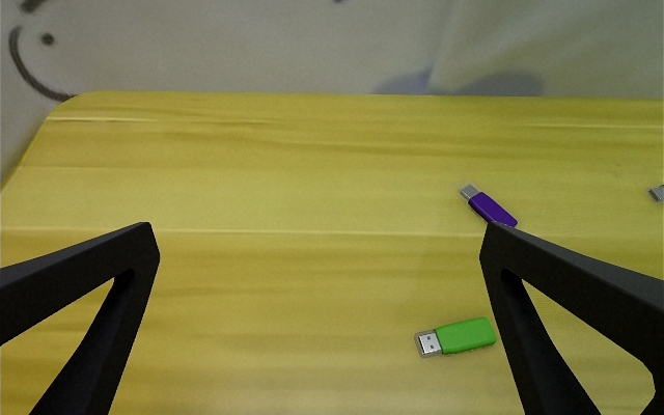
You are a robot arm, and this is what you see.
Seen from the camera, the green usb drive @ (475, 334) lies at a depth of 26 cm.
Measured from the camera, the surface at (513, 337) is 10 cm away.
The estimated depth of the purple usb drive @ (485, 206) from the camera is 32 cm.
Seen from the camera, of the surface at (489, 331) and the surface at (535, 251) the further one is the surface at (489, 331).
